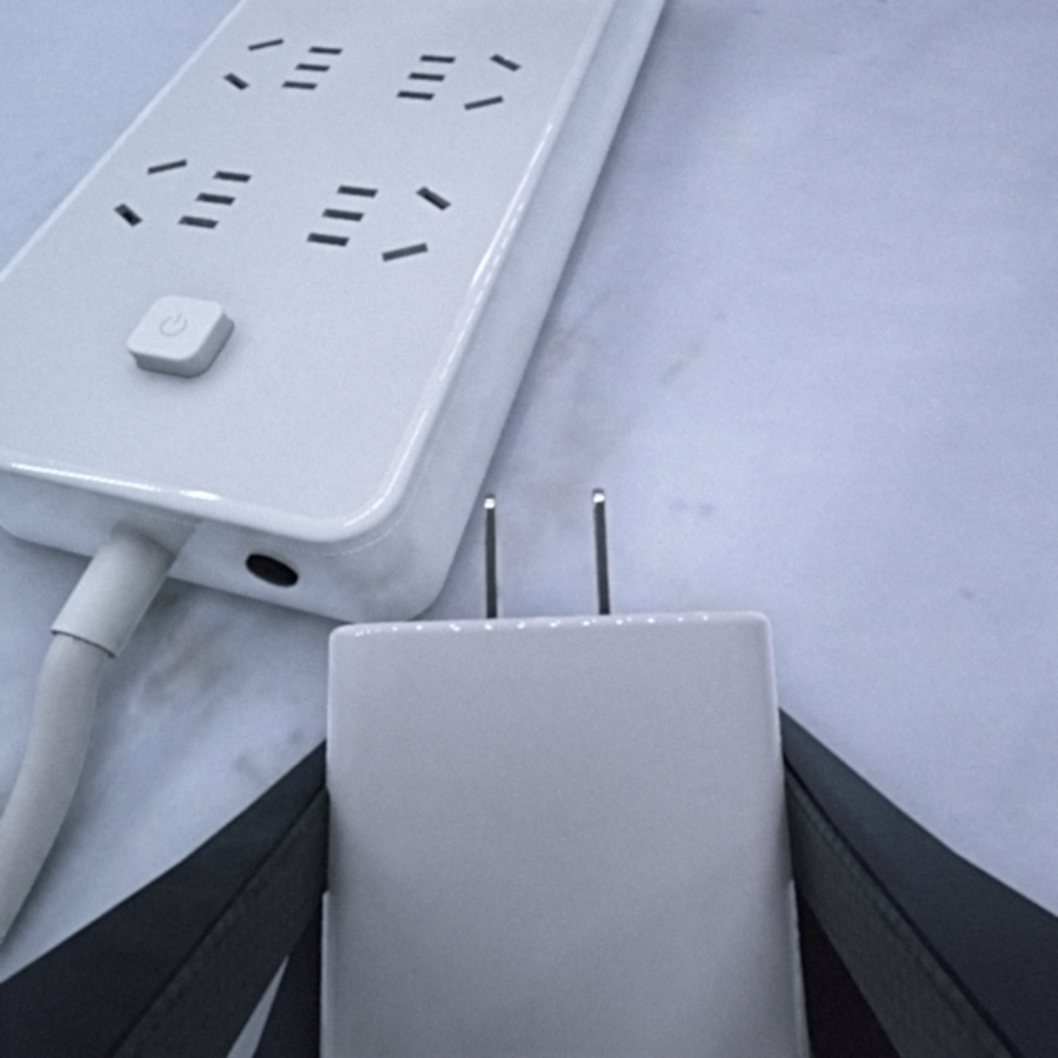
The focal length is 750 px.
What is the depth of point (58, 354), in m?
0.117
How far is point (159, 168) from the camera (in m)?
0.141
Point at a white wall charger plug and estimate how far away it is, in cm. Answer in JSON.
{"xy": [573, 810], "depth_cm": 7.0}
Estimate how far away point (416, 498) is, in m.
0.104
